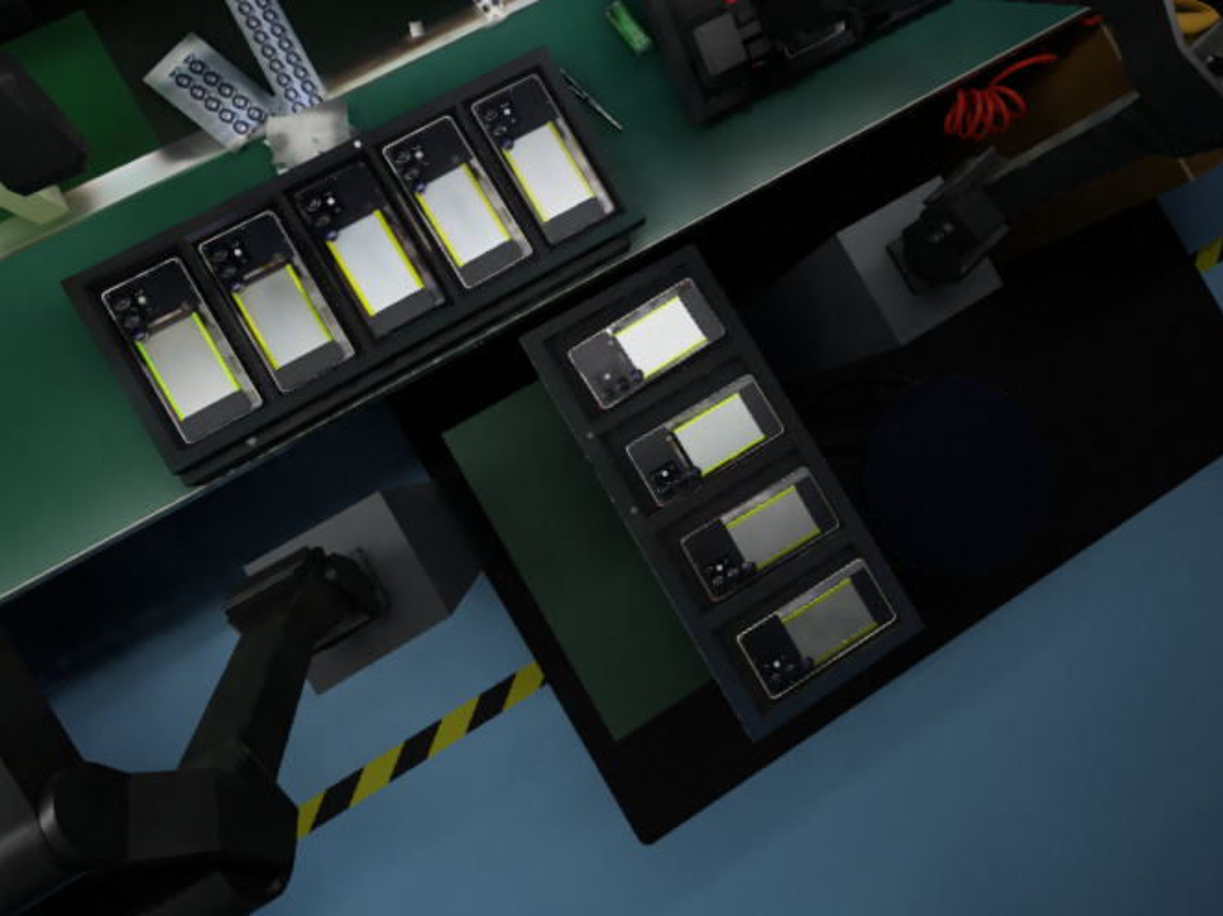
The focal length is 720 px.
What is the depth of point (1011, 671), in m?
1.510
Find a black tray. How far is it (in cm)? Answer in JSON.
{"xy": [117, 268], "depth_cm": 67.3}
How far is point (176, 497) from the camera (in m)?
0.717
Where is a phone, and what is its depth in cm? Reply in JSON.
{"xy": [551, 148], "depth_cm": 73.9}
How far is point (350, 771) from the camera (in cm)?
133.8
